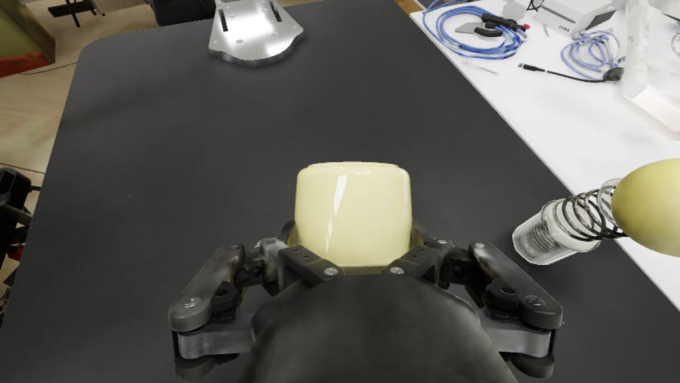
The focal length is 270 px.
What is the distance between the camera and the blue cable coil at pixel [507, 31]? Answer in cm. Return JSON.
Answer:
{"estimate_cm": 59.7}
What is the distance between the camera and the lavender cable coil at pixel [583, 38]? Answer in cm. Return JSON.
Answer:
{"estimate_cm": 55.8}
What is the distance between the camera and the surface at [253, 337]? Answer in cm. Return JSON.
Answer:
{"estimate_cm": 9.6}
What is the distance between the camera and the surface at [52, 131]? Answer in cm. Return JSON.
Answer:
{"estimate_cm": 140.7}
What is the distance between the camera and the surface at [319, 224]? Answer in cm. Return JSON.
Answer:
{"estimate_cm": 17.0}
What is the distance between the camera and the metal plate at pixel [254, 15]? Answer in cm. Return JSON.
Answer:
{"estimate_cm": 56.9}
